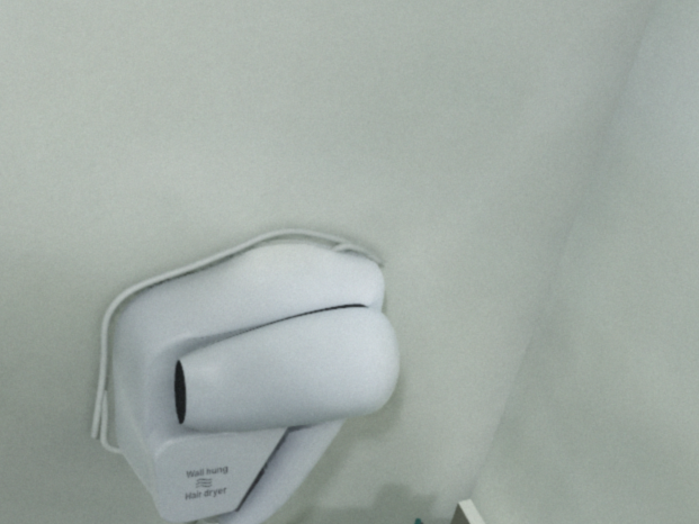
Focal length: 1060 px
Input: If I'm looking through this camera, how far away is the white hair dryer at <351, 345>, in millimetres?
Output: 662 millimeters from the camera.
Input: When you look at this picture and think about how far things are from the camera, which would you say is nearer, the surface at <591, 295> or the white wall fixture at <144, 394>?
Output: Should be the white wall fixture at <144, 394>.
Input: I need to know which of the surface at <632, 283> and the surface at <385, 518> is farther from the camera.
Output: The surface at <385, 518> is further.
